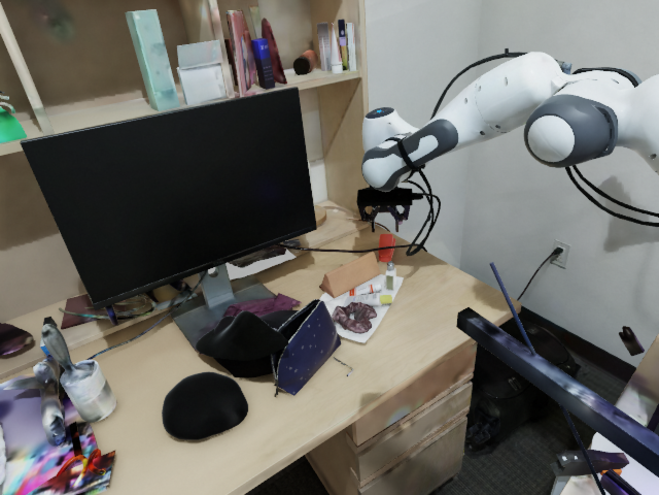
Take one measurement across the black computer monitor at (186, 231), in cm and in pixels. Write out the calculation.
True size ≈ 53.0 cm
Edges: (70, 255), (313, 207)
Size in the image = √((313 - 70)² + (255 - 207)²) = 248 px
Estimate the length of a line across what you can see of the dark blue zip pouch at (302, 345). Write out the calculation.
True size ≈ 17.4 cm
Edges: (273, 375), (331, 317)
Size in the image = √((331 - 273)² + (375 - 317)²) = 82 px
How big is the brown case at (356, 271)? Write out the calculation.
True size ≈ 16.8 cm
Edges: (322, 289), (376, 262)
Size in the image = √((376 - 322)² + (289 - 262)²) = 60 px
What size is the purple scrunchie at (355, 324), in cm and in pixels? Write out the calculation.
True size ≈ 9.0 cm
Edges: (334, 310), (370, 322)
Size in the image = √((370 - 334)² + (322 - 310)²) = 38 px
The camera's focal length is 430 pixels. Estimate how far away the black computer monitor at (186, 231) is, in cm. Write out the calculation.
Depth = focal length · true size / size in the image = 430 · 53.0 / 248 = 91.9 cm
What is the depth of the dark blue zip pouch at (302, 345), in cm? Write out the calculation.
Depth = focal length · true size / size in the image = 430 · 17.4 / 82 = 91.2 cm
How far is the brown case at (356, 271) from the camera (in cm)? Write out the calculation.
Depth = focal length · true size / size in the image = 430 · 16.8 / 60 = 120.4 cm
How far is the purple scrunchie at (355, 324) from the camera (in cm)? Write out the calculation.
Depth = focal length · true size / size in the image = 430 · 9.0 / 38 = 101.8 cm
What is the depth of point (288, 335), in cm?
89.6
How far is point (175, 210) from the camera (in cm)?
89.5
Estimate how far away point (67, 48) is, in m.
0.982
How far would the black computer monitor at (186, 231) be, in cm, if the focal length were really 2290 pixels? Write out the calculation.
Depth = focal length · true size / size in the image = 2290 · 53.0 / 248 = 489.4 cm
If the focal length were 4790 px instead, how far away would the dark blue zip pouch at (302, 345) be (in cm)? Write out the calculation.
Depth = focal length · true size / size in the image = 4790 · 17.4 / 82 = 1016.4 cm
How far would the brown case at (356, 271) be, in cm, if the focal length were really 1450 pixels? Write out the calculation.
Depth = focal length · true size / size in the image = 1450 · 16.8 / 60 = 406.0 cm
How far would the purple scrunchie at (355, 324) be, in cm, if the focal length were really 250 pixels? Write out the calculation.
Depth = focal length · true size / size in the image = 250 · 9.0 / 38 = 59.2 cm
